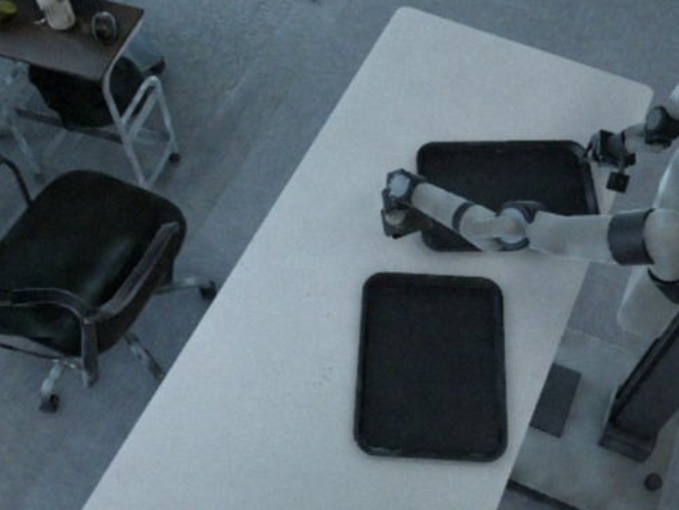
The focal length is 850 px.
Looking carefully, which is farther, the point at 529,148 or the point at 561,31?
the point at 561,31

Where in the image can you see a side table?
(149, 155)

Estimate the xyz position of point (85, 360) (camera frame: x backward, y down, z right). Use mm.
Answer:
(-2093, 257, -620)

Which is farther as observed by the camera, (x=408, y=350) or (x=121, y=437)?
(x=121, y=437)

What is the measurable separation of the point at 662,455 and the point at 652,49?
1.696 meters

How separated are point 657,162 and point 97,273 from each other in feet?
6.315

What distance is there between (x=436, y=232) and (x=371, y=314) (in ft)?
0.835

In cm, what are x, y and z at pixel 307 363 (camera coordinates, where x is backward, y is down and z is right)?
(-179.7, 22.8, -6.8)

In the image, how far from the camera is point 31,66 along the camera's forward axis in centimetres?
251.7

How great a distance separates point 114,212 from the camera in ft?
7.649

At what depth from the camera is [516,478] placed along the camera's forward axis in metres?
2.230

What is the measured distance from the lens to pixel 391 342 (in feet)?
5.952

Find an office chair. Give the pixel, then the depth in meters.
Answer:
(82, 309), 1.954 meters

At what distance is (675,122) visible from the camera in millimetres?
1767

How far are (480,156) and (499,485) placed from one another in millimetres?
795

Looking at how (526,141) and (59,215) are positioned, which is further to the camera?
(59,215)

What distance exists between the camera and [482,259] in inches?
75.59

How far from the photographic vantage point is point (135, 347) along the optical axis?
8.147 ft

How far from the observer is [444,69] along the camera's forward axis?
221.6 cm

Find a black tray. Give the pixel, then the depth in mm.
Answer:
[450, 382], 1765 mm
